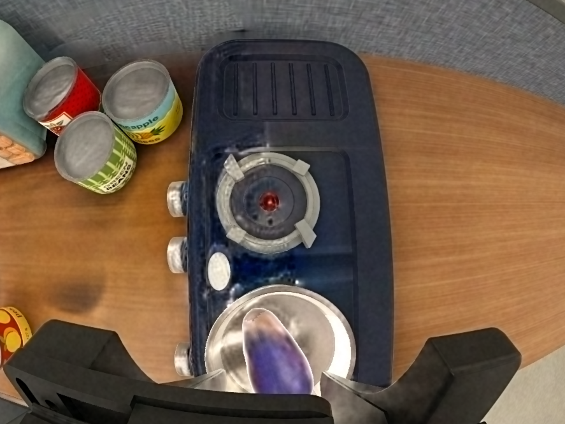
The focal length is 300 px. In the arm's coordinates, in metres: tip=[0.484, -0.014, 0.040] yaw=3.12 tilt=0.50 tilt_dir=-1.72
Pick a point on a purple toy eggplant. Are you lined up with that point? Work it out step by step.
Purple toy eggplant: at (266, 349)
Where the gripper would land: (272, 368)
Error right in the picture ≈ -0.003 m
Error up in the picture ≈ 0.011 m
Picture right, in the arm's axes = (cos(yaw), sin(yaw)) = (cos(3.12), sin(3.12)) = (-1.000, 0.022)
Picture up, in the arm's axes = (-sin(yaw), cos(yaw)) = (-0.022, -1.000)
Move = error right · picture right + error up · picture up = -0.003 · (-1.000, 0.022) + 0.011 · (-0.022, -1.000) = (0.003, -0.011) m
Goal = tip + move = (0.484, -0.014) + (0.003, -0.011) = (0.487, -0.025) m
Distance to move = √(0.003² + (-0.011)²) = 0.011 m
Lined up (within 0.02 m)? 0.011 < 0.02, so yes
